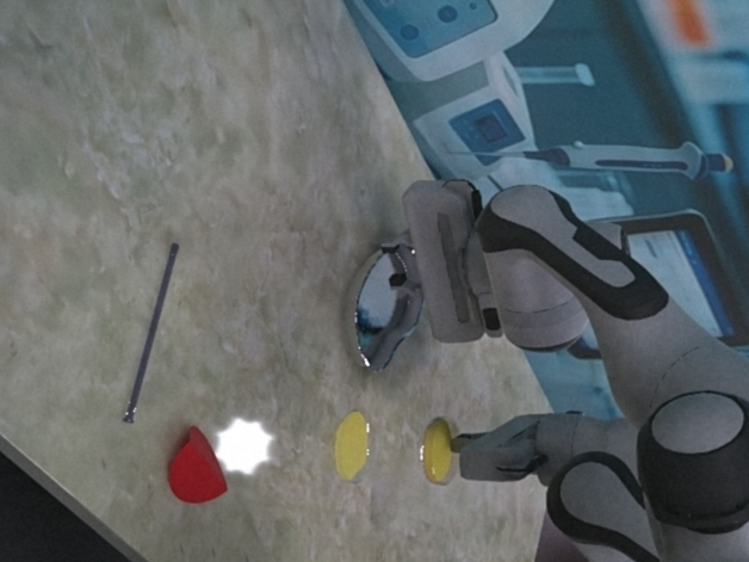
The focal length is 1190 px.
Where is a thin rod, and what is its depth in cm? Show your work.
Position in the image: (175, 248)
Endpoints: (127, 423), (175, 242)
Size in pixels = sqrt((175 - 127)^2 + (423 - 242)^2) = 187 px
Physical size ≈ 17.4 cm
Depth = focal length * physical size / size in pixels = 1190 * 17.4 / 187 = 110.7 cm
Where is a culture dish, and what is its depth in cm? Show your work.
Position in the image: (354, 437)
Endpoints: (354, 409), (354, 484)
Size in pixels = 484 - 409 = 75 px
Physical size ≈ 9.2 cm
Depth = focal length * physical size / size in pixels = 1190 * 9.2 / 75 = 146.0 cm
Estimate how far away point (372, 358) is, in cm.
146.6
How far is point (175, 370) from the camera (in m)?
1.12
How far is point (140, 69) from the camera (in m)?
1.08
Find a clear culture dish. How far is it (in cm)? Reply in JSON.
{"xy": [432, 430], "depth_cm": 143.5}
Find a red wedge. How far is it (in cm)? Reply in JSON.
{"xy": [195, 457], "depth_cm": 110.9}
